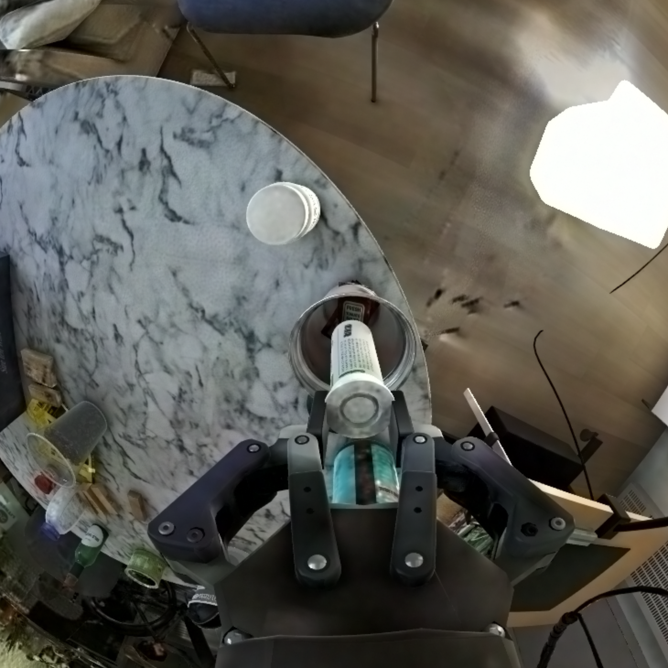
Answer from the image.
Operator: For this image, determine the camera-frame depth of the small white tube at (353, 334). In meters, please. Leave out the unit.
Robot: 0.211
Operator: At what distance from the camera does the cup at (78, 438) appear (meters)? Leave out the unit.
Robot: 0.379
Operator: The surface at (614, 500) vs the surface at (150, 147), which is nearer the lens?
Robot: surface at (150, 147)
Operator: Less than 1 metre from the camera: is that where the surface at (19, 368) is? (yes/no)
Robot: Yes.
